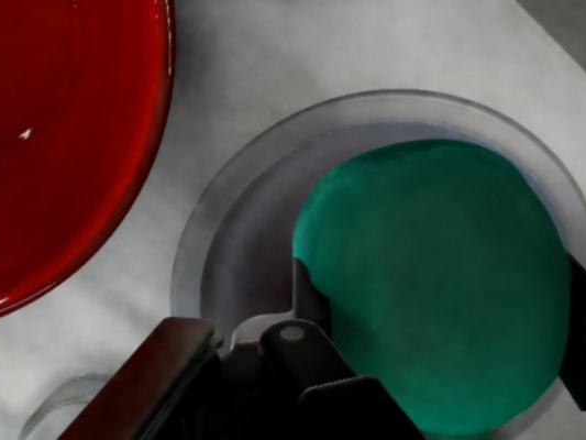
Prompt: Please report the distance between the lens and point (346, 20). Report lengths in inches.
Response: 9.2 in.

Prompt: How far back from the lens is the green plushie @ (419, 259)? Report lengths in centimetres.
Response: 13.0 cm.

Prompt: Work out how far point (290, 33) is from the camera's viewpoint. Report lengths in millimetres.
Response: 234 mm.

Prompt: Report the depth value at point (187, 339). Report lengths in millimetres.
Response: 113 mm.

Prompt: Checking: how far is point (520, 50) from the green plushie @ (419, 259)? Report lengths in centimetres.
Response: 13.7 cm.

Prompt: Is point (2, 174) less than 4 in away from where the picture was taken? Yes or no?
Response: No.

